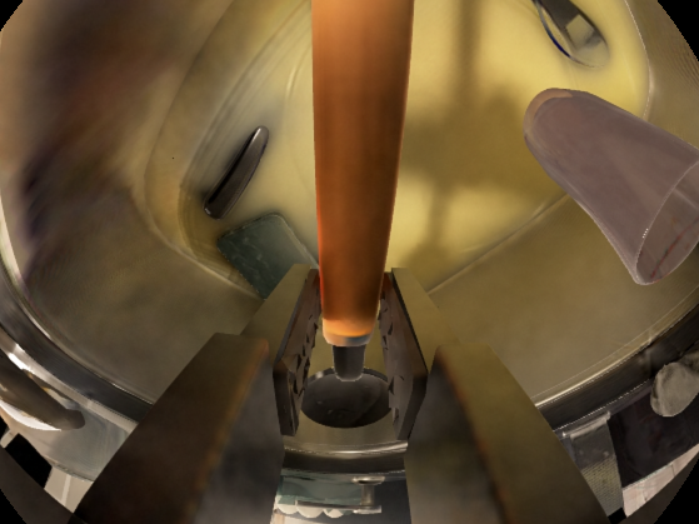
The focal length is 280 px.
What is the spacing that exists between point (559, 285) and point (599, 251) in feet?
0.136

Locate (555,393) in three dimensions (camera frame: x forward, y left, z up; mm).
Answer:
(139, -138, -87)

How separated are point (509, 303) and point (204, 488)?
230 millimetres

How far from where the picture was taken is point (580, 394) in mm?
127

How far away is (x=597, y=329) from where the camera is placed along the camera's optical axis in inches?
5.27

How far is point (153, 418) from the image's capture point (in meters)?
0.017

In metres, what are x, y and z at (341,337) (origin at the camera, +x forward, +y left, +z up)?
(0.076, 0.002, -0.021)

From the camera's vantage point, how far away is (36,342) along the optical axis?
97 millimetres

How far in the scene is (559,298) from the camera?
16.5 centimetres

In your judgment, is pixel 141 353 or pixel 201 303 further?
pixel 201 303

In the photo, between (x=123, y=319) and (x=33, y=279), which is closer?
(x=33, y=279)

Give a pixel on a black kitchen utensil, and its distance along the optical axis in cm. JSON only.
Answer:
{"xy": [575, 48], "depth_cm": 10.3}

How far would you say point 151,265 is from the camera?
0.206 metres

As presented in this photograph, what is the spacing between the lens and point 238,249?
223 mm

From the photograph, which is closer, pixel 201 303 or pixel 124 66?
pixel 124 66

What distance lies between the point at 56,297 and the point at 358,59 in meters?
0.215

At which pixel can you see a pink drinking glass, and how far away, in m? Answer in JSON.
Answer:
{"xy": [613, 148], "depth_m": 0.078}

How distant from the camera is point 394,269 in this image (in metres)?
0.069

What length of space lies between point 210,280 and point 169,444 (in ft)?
0.847

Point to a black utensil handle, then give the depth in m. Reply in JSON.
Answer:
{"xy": [228, 184], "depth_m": 0.184}
